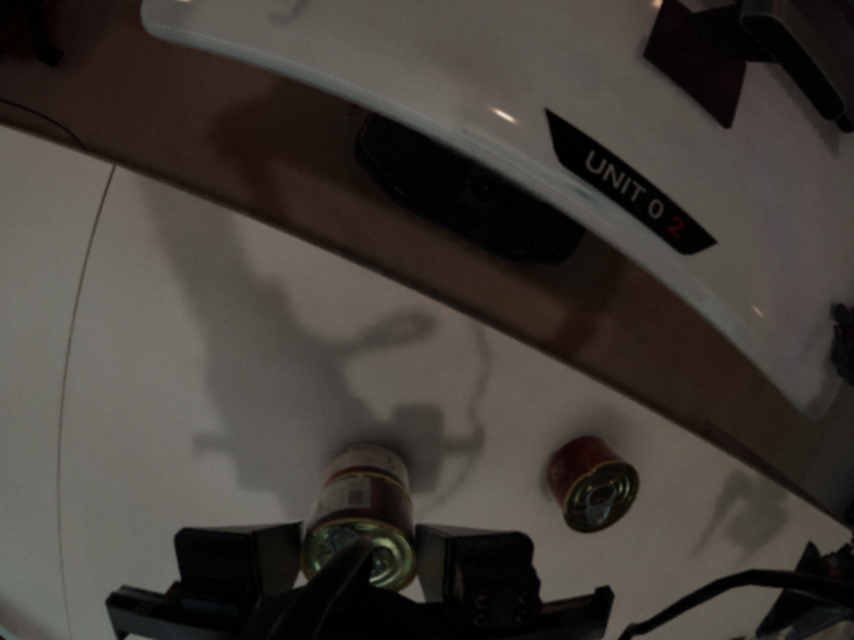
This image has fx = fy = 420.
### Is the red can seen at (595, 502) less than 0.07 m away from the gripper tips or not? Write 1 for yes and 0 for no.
0

